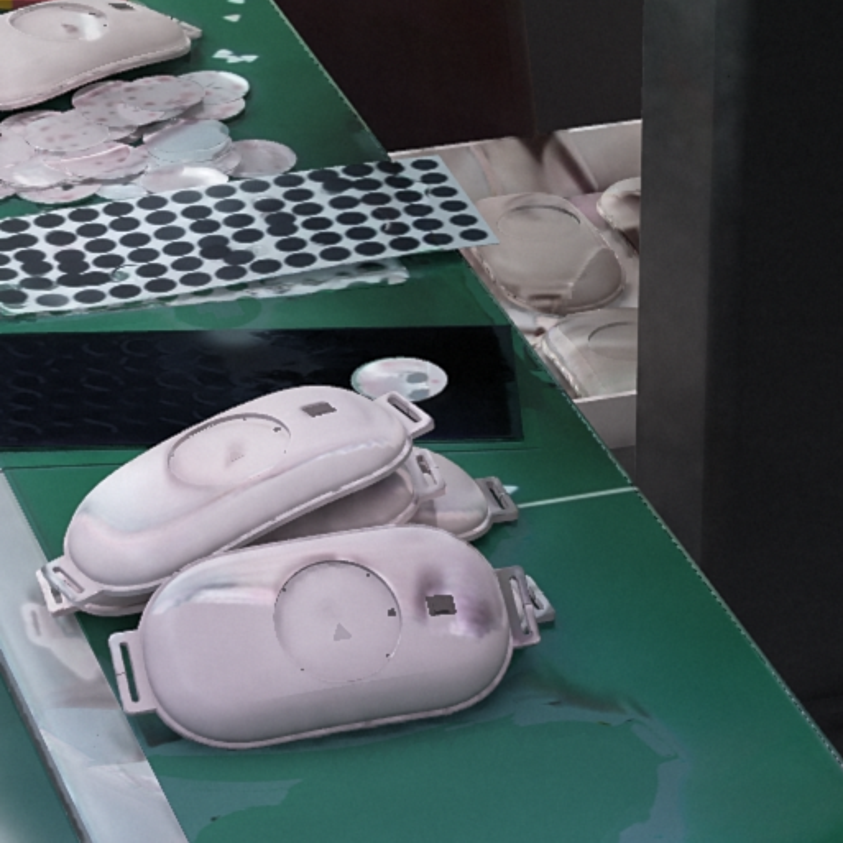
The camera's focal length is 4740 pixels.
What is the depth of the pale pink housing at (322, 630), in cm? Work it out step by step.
True size ≈ 9.4 cm
Opposite edges: (306, 537), (341, 732)
Apparent size = sqrt((341 - 306)^2 + (732 - 537)^2) = 198 px
Depth = focal length * true size / apparent size = 4740 * 9.4 / 198 = 225.0 cm
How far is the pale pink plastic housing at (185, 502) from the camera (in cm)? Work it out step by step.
True size ≈ 20.1 cm
Opposite edges: (42, 573), (402, 396)
Apparent size = sqrt((402 - 42)^2 + (573 - 396)^2) = 401 px
Depth = focal length * true size / apparent size = 4740 * 20.1 / 401 = 237.6 cm
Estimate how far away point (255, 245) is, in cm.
263.1
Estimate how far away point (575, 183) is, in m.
3.509
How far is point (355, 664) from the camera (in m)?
2.185
